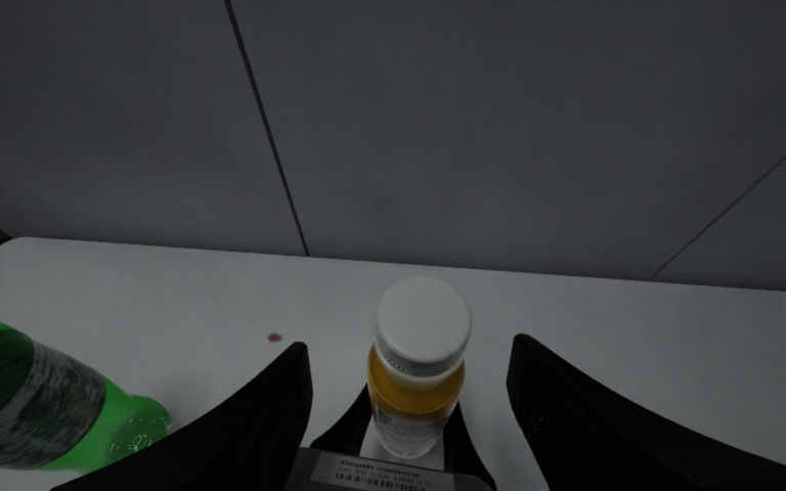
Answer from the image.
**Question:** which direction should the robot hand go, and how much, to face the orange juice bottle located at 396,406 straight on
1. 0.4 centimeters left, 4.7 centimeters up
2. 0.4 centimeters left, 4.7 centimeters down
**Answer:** 2

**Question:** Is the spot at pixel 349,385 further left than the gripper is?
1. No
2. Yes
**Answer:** 2

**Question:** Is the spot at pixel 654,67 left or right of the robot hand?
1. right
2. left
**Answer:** 1

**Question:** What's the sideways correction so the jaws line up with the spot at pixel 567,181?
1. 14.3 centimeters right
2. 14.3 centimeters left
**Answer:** 1

